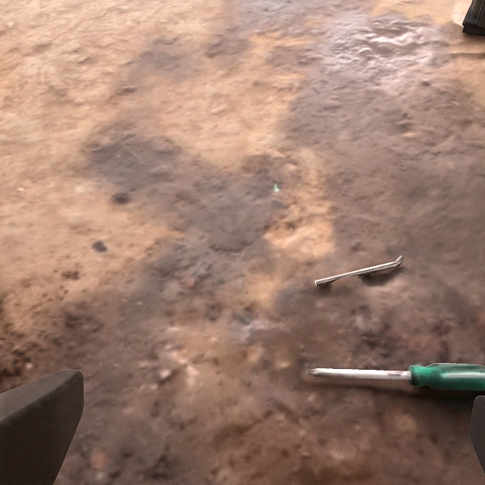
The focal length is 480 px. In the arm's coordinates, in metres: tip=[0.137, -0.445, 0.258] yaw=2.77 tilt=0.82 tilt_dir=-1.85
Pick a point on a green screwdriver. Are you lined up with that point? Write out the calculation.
Green screwdriver: pixel (466, 371)
Going straight down, the gripper lands: below the picture
Gap right in the picture ~ 0.133 m
Gap up in the picture ~ 0.101 m
Picture right, in the arm's axes = (cos(yaw), sin(yaw)) = (cos(2.77), sin(2.77)) = (-0.932, 0.363)
Picture up, in the arm's axes = (-sin(yaw), cos(yaw)) = (-0.363, -0.932)
Move = gap right * picture right + gap up * picture up = 0.133 * (-0.932, 0.363) + 0.101 * (-0.363, -0.932) = (-0.161, -0.046) m
New position = tip + move = (0.137, -0.445) + (-0.161, -0.046) = (-0.024, -0.491) m
Length of the move = sqrt((-0.161)**2 + (-0.046)**2) = 0.167 m
Lined up (within 0.02 m)? 0.167 >= 0.02, so no
